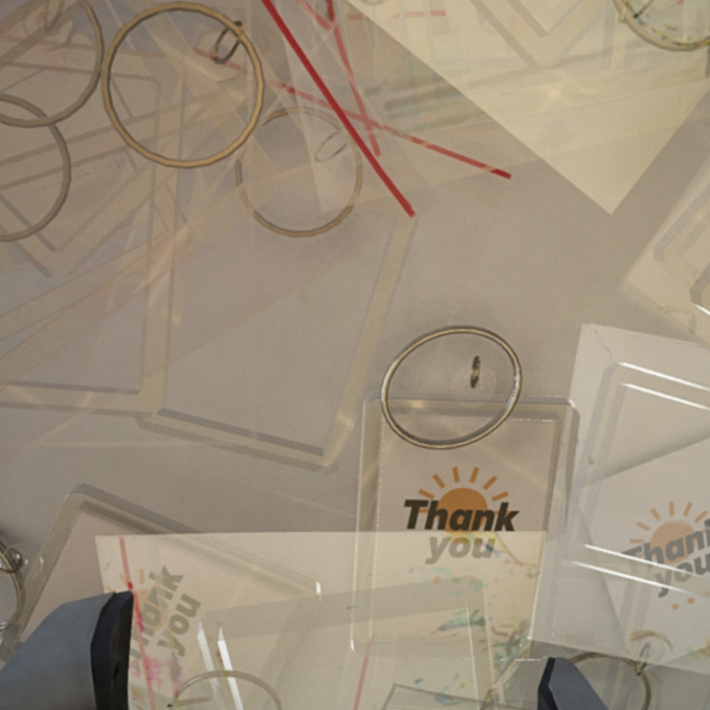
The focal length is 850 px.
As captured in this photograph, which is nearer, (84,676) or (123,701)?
(84,676)

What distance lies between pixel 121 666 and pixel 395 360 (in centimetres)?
7.6

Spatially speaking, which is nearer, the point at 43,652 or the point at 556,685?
the point at 43,652

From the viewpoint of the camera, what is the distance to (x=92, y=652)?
0.14m

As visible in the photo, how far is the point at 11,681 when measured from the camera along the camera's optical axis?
0.422ft

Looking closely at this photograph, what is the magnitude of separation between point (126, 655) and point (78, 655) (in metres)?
0.02

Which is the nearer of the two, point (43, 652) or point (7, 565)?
point (43, 652)

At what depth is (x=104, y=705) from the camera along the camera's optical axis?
131 mm

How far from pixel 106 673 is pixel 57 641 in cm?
1.0

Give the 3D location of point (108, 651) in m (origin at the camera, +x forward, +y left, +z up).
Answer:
(0.136, 0.039, -0.047)

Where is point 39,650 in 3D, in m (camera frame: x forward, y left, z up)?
(0.135, 0.050, -0.047)

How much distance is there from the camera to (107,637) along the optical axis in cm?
13.8

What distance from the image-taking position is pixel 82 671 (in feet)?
0.43

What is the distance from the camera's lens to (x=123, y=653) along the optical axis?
0.15m

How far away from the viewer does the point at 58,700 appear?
129 mm

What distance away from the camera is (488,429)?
0.17m

